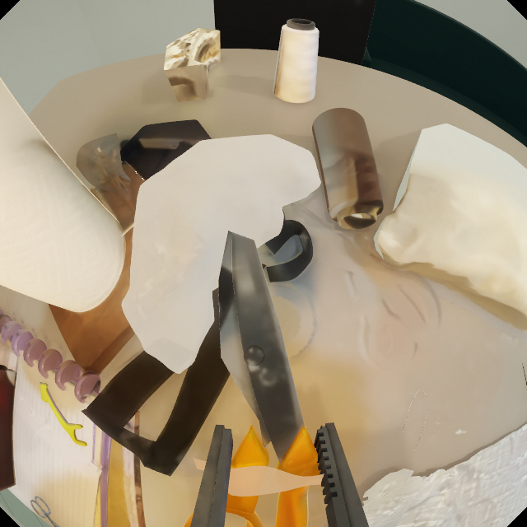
What two moves in the plane at right angles to the fingers would put the TCP in line with the white lined paper at [46, 434] (m)? No need to be exact.
left by 0.21 metres, down by 0.10 metres
Is the brown thread spool at [346, 131] rightward of where the gripper currently is? Return a boolean.
true
Which way should the end effector shift to line up with the white pillow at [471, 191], left or right?
right
would 0.051 metres of forward travel leave the gripper short of the white pillow
Return a boolean.
true
lateral delta fingertips to the white thread cone at [293, 85]
[m] No need to be exact.
right by 0.03 metres
I'm aiming for the orange-handled scissors at [244, 296]: left or right from here?
left
The white fabric at [164, 300] sideways from the fingers: how far (m)? No need to be exact.
left by 0.07 metres
